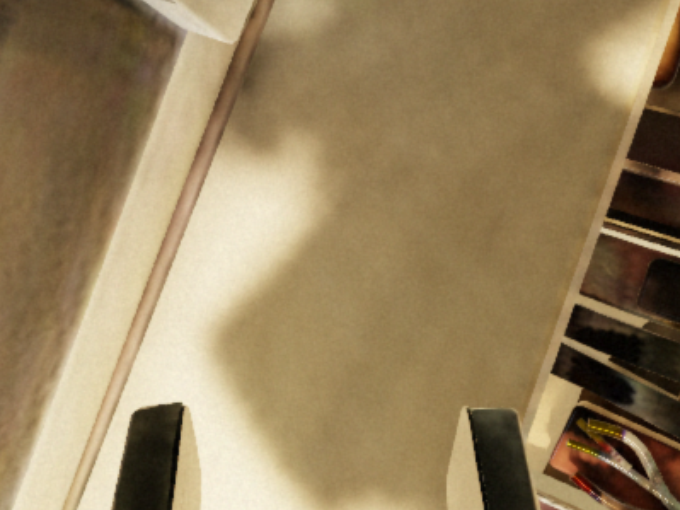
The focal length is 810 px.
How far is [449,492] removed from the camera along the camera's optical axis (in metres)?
0.117

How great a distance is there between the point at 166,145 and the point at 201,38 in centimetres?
4.3

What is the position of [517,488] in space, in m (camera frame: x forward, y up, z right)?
(0.096, -0.027, 0.021)

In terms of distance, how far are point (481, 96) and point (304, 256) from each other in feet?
0.314

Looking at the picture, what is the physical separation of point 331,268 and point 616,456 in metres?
0.198

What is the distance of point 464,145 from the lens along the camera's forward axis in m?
0.318

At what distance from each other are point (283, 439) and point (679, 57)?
282 mm

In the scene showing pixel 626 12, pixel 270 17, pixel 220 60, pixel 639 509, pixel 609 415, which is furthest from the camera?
pixel 609 415

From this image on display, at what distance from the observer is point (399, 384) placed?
0.320 metres

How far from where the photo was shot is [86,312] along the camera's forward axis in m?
0.306

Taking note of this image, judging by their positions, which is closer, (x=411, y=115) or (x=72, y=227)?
(x=72, y=227)

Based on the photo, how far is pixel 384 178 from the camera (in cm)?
32.9

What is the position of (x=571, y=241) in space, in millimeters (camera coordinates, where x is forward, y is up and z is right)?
(300, 5, 84)

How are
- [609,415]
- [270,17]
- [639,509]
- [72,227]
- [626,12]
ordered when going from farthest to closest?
[609,415], [639,509], [270,17], [626,12], [72,227]

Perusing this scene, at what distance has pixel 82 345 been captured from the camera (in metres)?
0.312

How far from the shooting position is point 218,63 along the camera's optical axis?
1.066ft

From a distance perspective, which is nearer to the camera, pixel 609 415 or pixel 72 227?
pixel 72 227

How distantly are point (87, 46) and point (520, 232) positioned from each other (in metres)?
0.166

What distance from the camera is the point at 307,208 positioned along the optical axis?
0.340 meters

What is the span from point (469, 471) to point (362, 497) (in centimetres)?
23.0

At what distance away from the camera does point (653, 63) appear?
0.310 metres

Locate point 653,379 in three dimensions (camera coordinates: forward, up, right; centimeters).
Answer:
(47.2, -7.1, 17.9)

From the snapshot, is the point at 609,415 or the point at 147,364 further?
the point at 609,415
